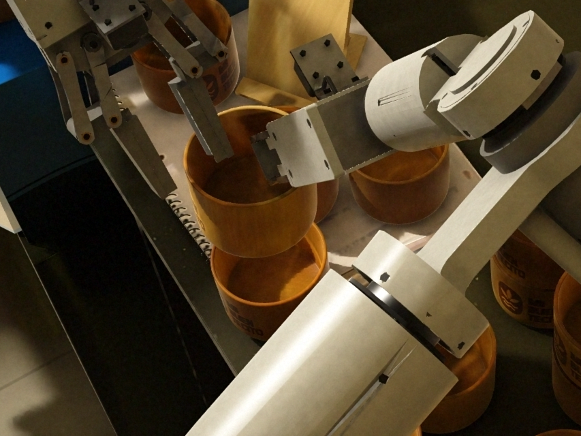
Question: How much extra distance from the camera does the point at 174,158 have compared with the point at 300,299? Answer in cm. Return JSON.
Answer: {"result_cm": 15.8}

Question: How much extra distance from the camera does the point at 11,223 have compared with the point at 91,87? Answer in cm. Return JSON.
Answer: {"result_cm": 50.4}

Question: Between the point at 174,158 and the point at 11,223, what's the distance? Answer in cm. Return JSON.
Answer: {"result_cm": 25.7}

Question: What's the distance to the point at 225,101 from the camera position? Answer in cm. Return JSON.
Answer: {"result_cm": 121.4}

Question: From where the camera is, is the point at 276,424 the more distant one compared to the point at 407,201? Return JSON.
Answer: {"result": false}

